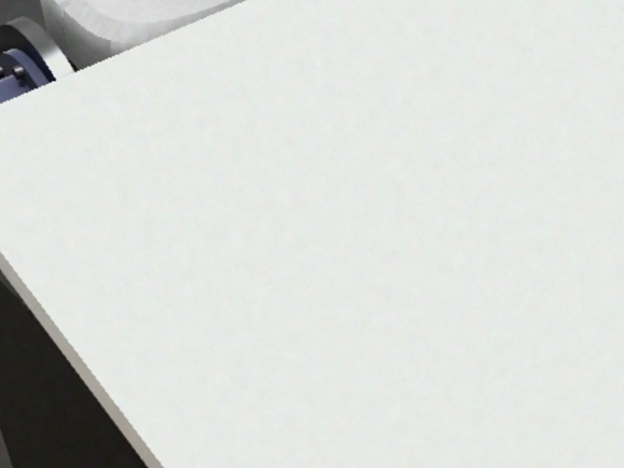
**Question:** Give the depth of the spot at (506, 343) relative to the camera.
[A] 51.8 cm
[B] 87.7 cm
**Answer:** A

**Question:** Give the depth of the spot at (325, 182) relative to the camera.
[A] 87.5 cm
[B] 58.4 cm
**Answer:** B

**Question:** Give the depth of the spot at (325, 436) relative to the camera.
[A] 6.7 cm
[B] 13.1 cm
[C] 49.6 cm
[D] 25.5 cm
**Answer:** C

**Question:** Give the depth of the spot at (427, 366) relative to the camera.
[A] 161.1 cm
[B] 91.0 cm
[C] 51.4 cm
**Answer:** C

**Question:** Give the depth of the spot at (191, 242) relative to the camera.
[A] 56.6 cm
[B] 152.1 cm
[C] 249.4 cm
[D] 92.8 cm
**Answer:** A

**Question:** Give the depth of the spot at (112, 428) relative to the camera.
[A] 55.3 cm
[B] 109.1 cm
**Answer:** A

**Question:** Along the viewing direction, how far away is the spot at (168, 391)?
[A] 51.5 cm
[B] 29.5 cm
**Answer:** A

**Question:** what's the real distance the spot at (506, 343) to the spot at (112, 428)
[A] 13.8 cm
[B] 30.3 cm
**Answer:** A

